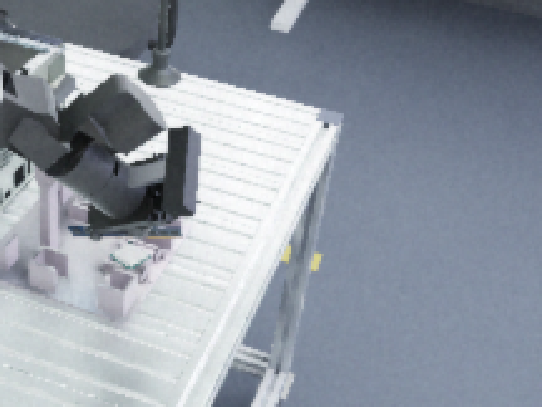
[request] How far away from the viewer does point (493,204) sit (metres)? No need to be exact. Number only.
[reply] 2.7
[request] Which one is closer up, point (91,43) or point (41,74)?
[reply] point (41,74)
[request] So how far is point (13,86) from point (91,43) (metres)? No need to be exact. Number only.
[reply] 1.4
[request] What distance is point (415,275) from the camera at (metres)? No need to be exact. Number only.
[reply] 2.4
